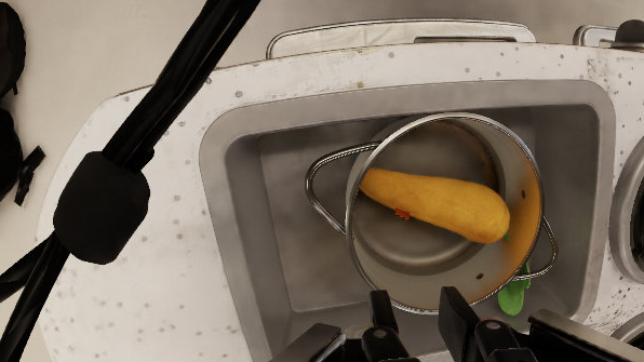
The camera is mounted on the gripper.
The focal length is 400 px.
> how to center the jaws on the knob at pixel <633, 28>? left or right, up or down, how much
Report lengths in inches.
right by 8 inches, up by 7 inches
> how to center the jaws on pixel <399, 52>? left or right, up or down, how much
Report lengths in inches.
left by 0 inches, up by 5 inches
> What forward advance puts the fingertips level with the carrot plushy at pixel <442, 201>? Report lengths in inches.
~4 inches
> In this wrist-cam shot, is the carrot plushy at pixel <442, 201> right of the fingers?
yes
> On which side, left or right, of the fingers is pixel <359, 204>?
left
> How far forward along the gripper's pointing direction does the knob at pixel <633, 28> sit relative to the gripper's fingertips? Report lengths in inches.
~4 inches
